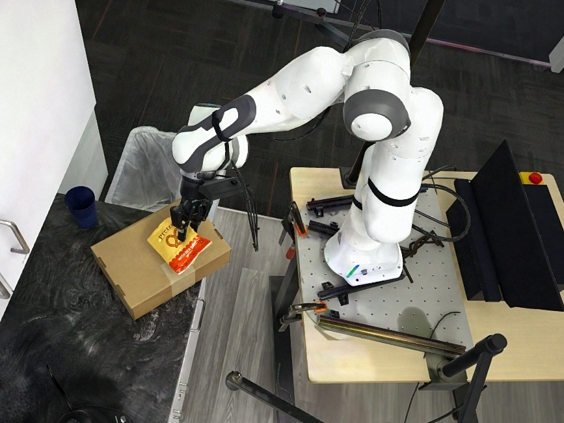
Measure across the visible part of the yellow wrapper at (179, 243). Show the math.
Actual size ≈ 13.1 cm
Edges: (159, 224), (195, 258)
Size in pixels = √((195 − 159)² + (258 − 224)²) = 50 px
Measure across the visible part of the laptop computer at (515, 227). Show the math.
Actual size ≈ 43.1 cm
Edges: (495, 150), (537, 308)
Size in pixels = √((537 − 495)² + (308 − 150)²) = 163 px
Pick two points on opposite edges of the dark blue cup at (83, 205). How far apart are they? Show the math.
Actual size ≈ 7.8 cm
Edges: (70, 213), (95, 200)
Size in pixels = √((95 − 70)² + (213 − 200)²) = 28 px
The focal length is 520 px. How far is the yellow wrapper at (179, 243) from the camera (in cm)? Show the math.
Distance from the camera = focal length × actual size / size in pixels = 520 × 13.1 / 50 = 136.2 cm
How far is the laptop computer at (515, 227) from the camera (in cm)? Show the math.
Distance from the camera = focal length × actual size / size in pixels = 520 × 43.1 / 163 = 137.5 cm
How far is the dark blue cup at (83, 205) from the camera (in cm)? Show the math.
Distance from the camera = focal length × actual size / size in pixels = 520 × 7.8 / 28 = 144.9 cm
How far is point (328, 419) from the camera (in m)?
2.156
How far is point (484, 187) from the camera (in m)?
1.437
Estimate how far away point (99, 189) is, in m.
2.446
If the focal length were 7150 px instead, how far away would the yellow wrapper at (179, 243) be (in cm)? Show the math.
Distance from the camera = focal length × actual size / size in pixels = 7150 × 13.1 / 50 = 1873.3 cm
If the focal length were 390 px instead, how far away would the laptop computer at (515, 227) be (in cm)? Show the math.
Distance from the camera = focal length × actual size / size in pixels = 390 × 43.1 / 163 = 103.1 cm
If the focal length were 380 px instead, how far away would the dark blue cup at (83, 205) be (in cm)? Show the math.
Distance from the camera = focal length × actual size / size in pixels = 380 × 7.8 / 28 = 105.9 cm
